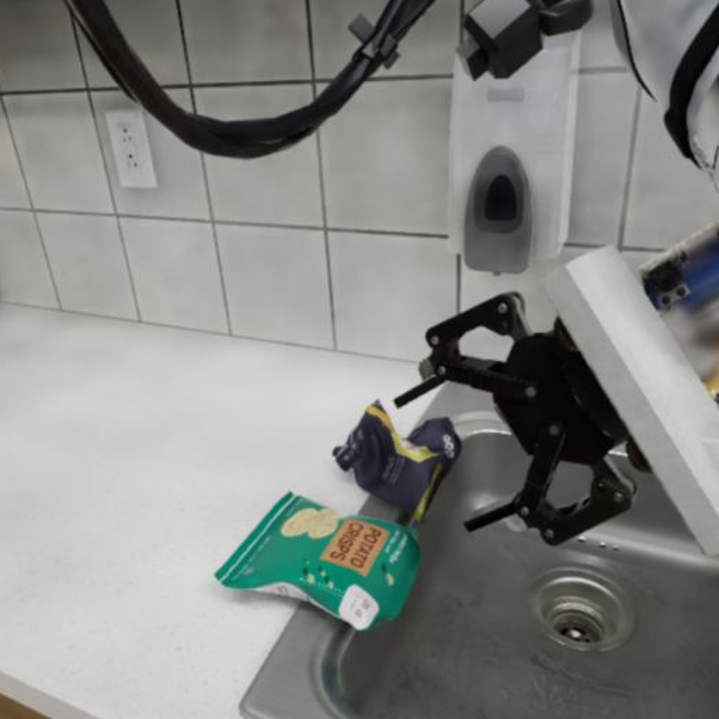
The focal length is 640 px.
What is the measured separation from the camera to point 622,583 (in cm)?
75.1

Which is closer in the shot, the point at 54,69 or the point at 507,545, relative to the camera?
the point at 507,545

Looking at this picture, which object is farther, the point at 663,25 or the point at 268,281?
the point at 268,281

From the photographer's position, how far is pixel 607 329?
266 mm

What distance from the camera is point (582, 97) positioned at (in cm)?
73.6

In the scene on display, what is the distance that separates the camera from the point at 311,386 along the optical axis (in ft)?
3.087

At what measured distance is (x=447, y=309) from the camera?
924 mm

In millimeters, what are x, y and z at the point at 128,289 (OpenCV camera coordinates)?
(-421, -127, 1169)

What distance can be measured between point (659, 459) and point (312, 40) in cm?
74.9

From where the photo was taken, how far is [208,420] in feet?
2.865

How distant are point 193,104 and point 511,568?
77.8cm

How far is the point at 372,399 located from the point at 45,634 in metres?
0.480

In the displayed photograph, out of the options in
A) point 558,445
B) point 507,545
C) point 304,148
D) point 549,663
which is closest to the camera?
point 558,445

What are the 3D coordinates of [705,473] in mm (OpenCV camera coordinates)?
(137, 45, 257)

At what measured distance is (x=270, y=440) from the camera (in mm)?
822

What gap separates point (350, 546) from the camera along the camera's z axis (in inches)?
22.71

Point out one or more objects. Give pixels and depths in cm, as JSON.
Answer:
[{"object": "wall-mounted dispenser", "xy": [499, 222], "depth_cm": 72.7}]

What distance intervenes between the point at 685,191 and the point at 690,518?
23.06 inches
